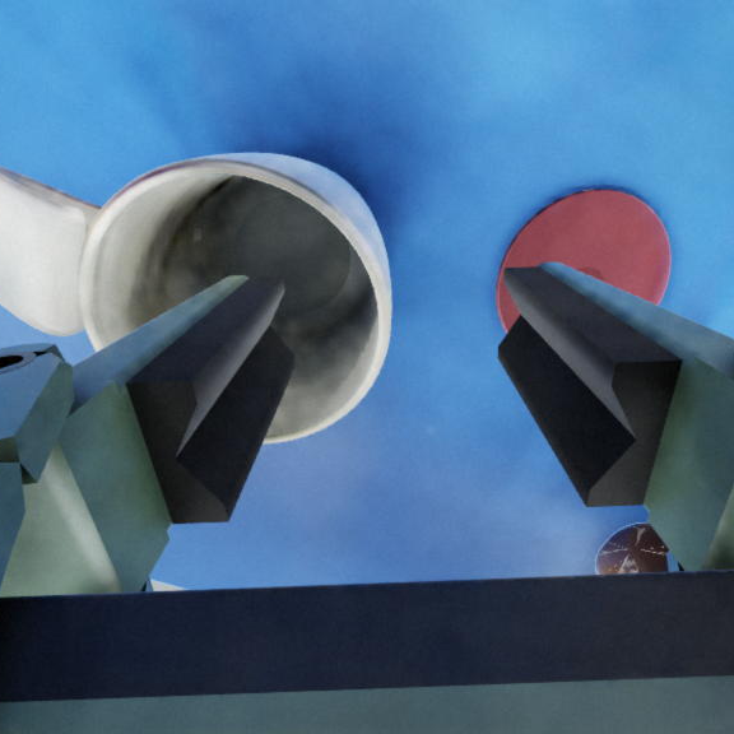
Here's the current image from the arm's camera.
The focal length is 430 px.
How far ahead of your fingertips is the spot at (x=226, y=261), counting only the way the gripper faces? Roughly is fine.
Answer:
4 inches
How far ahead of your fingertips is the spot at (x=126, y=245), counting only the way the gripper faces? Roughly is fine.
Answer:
1 inch
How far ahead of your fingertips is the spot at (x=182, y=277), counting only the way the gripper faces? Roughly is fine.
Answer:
3 inches
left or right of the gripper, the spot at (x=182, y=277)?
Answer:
left
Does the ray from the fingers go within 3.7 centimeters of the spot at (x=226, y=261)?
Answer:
no
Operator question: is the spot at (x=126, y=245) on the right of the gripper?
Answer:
no
